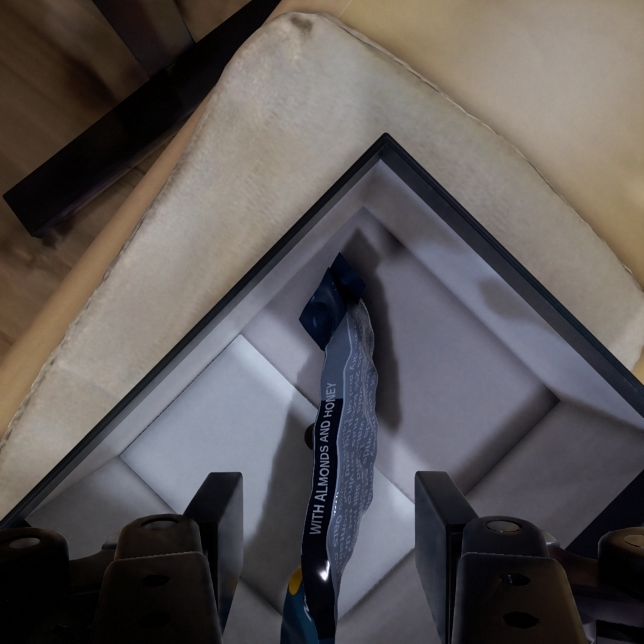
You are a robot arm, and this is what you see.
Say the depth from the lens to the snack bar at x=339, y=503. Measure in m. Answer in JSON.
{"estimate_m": 0.209}
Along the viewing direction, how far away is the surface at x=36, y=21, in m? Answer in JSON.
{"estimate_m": 1.050}
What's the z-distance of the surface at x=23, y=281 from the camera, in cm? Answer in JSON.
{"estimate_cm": 105.9}
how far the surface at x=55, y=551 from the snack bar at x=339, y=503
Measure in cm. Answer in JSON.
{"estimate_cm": 12.9}
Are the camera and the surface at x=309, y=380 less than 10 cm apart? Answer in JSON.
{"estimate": false}
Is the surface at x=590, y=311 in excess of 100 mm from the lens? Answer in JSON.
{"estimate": true}
